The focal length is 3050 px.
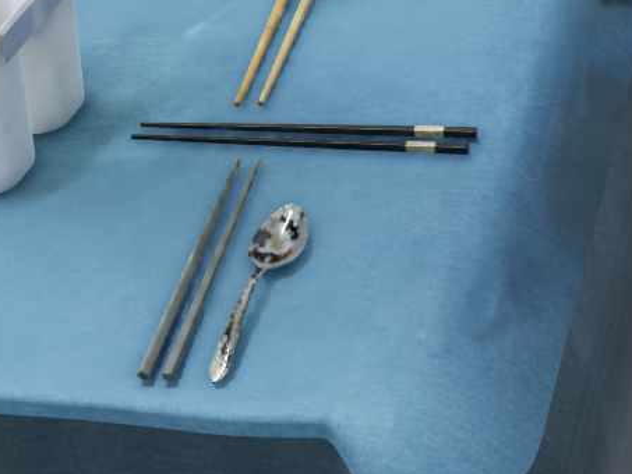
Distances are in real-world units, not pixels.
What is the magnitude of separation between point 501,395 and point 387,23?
0.42 m

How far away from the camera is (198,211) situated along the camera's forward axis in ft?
6.78

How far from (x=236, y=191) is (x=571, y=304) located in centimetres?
24.5

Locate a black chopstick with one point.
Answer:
(437, 147)

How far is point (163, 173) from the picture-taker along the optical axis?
210.7 cm

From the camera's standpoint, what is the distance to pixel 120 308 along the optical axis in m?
1.98

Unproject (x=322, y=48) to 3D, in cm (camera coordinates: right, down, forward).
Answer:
(0.5, -13.8, 222.0)

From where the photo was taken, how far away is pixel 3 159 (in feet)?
6.86

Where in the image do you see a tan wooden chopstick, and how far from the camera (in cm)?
(279, 7), 225.9 cm

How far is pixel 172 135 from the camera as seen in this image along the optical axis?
2138 mm

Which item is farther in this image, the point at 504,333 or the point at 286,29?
the point at 286,29

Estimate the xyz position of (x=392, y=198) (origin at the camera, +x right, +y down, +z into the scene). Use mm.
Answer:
(52, -26, 2054)

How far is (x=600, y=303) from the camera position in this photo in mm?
2041

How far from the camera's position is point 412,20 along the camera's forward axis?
7.345ft

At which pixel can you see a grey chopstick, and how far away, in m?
[187,324], 1.951 m

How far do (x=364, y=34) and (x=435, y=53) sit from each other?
62 mm

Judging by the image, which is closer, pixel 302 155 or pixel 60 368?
pixel 60 368

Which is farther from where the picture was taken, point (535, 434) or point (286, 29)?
point (286, 29)

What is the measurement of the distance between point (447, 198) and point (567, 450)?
217 mm

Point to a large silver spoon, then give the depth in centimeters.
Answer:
[283,240], 202.1 centimeters

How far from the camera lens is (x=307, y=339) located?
76.20 inches
